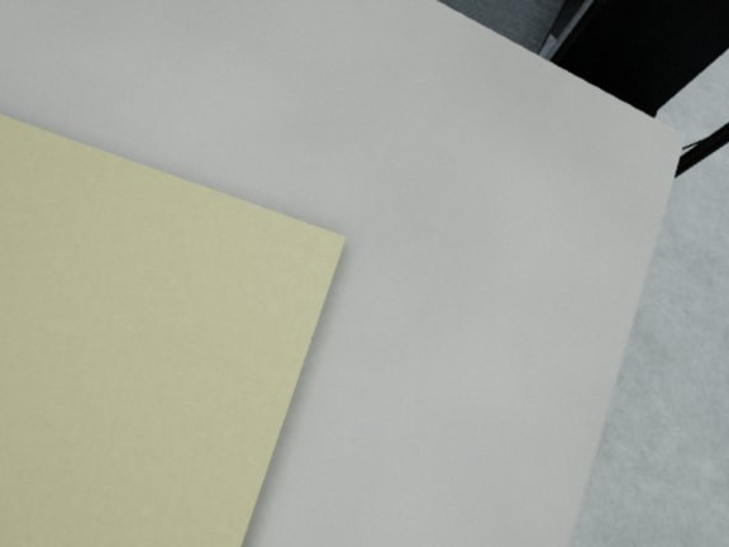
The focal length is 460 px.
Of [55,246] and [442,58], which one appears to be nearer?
[55,246]

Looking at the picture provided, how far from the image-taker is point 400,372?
207 mm

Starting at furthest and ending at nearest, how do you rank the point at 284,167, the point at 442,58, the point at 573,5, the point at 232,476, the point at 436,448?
the point at 573,5 → the point at 442,58 → the point at 284,167 → the point at 436,448 → the point at 232,476

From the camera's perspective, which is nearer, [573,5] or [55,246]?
[55,246]

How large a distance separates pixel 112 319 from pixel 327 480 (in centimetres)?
10.8

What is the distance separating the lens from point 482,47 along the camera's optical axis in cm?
29.4

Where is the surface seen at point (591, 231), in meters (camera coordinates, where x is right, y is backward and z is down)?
(0.122, -0.258, -0.023)

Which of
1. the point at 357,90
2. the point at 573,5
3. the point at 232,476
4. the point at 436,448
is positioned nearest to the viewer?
the point at 232,476

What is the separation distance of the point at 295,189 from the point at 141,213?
0.07m

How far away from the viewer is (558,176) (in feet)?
0.88

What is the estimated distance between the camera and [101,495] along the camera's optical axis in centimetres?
15.9

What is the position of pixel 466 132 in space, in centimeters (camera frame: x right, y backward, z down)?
(5.7, -26.6, -8.0)

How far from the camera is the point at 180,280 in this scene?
193mm

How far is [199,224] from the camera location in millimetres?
204

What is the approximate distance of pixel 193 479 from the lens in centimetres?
16.7

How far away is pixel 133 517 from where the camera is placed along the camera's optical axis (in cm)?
15.9

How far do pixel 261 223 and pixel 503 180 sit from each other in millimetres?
135

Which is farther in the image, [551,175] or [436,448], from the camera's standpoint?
[551,175]

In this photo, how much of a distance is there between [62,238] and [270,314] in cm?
9.3

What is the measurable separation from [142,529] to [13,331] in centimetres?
9.0

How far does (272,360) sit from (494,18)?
0.52 m

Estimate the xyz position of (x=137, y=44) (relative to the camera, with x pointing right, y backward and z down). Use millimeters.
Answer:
(-122, -241, -122)

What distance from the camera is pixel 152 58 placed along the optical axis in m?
0.24
